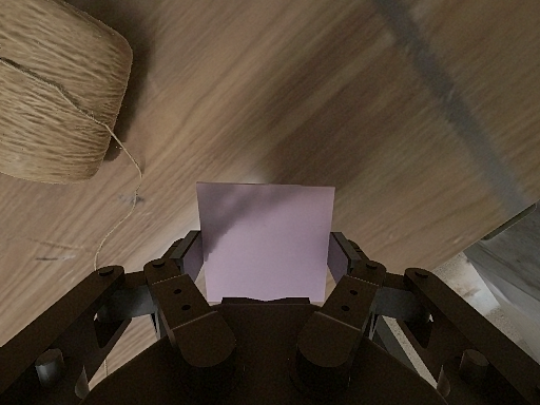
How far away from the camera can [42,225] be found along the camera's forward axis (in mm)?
230

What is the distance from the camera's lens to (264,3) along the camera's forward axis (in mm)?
184

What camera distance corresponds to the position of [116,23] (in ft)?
0.610

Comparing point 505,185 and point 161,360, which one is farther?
point 505,185

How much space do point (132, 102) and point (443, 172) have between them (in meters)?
0.281

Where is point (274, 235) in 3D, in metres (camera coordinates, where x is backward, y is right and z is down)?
(-0.145, 0.003, 0.020)

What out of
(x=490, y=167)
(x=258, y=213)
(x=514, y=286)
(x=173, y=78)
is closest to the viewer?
(x=258, y=213)

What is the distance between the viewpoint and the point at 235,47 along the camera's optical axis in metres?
0.192

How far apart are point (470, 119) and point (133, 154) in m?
0.297

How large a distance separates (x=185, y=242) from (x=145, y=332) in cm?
20.8

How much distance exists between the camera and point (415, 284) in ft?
0.305

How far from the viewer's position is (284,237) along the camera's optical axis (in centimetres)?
14.5

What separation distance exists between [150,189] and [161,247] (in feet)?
0.193

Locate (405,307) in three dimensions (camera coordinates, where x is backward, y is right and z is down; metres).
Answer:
(-0.098, 0.055, 0.043)

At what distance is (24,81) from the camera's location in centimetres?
13.3

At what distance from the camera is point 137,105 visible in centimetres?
20.2

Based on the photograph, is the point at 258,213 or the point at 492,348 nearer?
the point at 492,348
